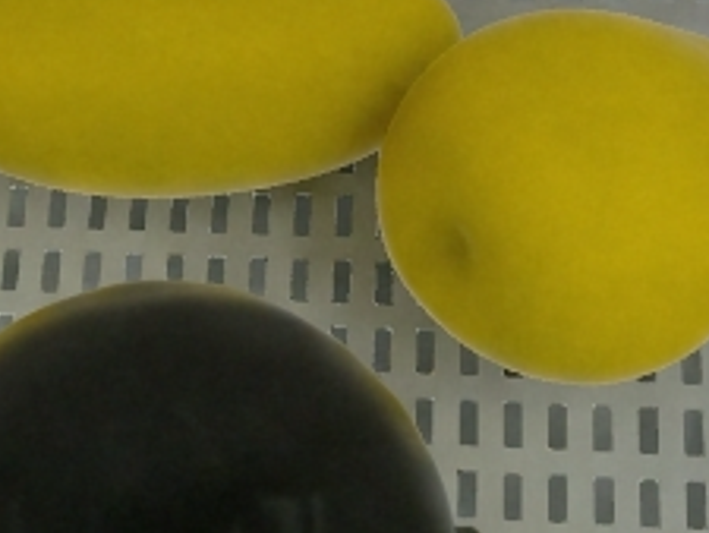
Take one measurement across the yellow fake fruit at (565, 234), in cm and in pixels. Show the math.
Physical span: about 7.1 cm
Opposite edges: (530, 378), (621, 12)
Span in pixels = sqrt((621 - 530)^2 + (378 - 12)^2) = 377 px
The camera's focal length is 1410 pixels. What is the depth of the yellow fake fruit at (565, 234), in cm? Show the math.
Distance from the camera = focal length * physical span / span in pixels = 1410 * 7.1 / 377 = 26.6 cm
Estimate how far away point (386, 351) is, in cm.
31.9
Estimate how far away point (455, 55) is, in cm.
27.2
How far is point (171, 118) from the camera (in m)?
0.267
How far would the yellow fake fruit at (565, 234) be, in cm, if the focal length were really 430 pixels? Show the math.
Distance from the camera = focal length * physical span / span in pixels = 430 * 7.1 / 377 = 8.1 cm
